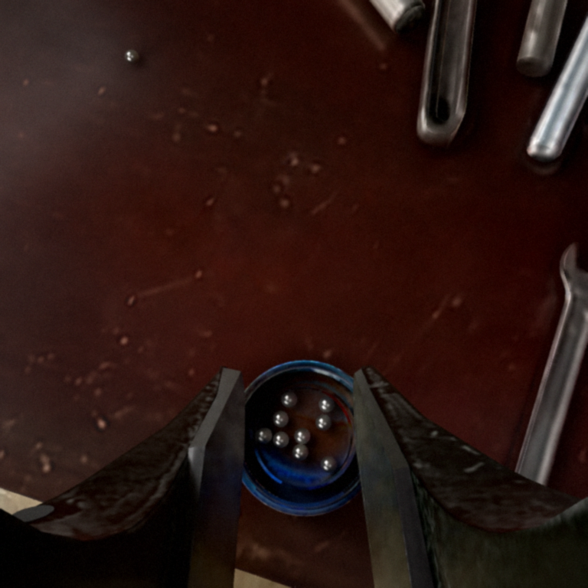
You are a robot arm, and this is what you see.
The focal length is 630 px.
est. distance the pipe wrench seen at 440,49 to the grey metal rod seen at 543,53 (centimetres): 3.3
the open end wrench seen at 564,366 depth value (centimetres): 19.1
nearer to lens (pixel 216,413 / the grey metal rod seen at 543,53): pixel 216,413
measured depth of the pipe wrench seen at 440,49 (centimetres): 20.4
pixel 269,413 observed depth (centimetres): 19.0
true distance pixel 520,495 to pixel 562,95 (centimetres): 16.5
